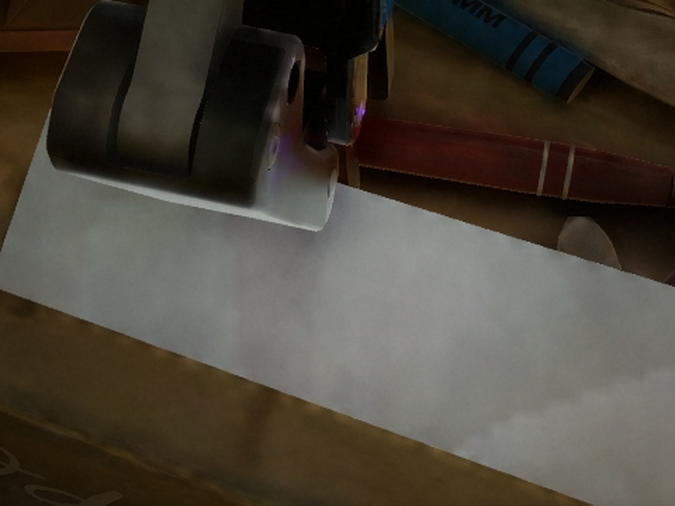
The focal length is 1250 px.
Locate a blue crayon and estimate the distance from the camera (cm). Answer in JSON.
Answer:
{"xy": [528, 47], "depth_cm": 27.0}

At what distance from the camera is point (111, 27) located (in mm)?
155

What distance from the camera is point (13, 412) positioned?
11.2 centimetres

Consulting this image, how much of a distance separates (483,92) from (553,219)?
1.42 inches

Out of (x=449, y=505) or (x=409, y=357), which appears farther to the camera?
(x=409, y=357)

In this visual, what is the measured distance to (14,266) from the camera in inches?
8.90

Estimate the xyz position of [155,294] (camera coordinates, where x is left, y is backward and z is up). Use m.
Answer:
(0.032, -0.221, -0.007)

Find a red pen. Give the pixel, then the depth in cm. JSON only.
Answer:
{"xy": [530, 173], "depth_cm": 25.1}

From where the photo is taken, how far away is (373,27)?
0.187 meters

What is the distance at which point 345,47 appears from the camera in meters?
0.193

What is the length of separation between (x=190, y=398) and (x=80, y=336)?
12mm

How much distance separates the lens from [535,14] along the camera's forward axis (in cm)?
27.3

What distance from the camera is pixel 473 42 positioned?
0.905 feet

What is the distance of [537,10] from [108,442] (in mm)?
188

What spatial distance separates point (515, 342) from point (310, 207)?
0.048m

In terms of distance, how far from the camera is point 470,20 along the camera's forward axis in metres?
0.275

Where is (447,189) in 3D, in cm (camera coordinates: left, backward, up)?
(-2.3, -25.9, 1.3)

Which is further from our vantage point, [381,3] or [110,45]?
[381,3]

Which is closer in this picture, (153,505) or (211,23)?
(153,505)
